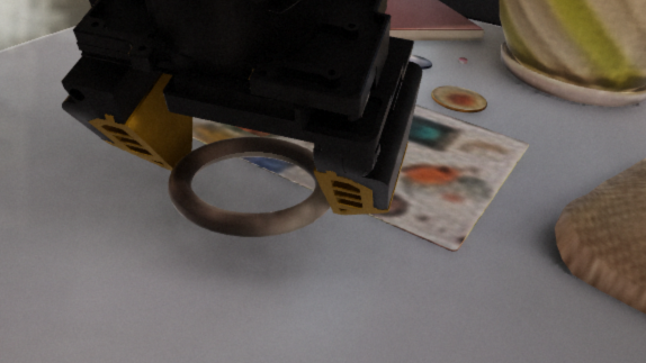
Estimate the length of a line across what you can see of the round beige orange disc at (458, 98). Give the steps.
Actual span ≈ 4.6 cm
Endpoints: (431, 92), (487, 106)
Span in the image = √((487 - 431)² + (106 - 92)²) = 58 px
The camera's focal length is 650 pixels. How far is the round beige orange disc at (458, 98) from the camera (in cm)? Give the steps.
Distance = focal length × actual span / span in the image = 650 × 4.6 / 58 = 51.6 cm
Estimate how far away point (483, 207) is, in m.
0.386
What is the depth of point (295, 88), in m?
0.193
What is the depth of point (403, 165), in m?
0.419
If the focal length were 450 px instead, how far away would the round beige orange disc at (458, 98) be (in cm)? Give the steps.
Distance = focal length × actual span / span in the image = 450 × 4.6 / 58 = 35.7 cm
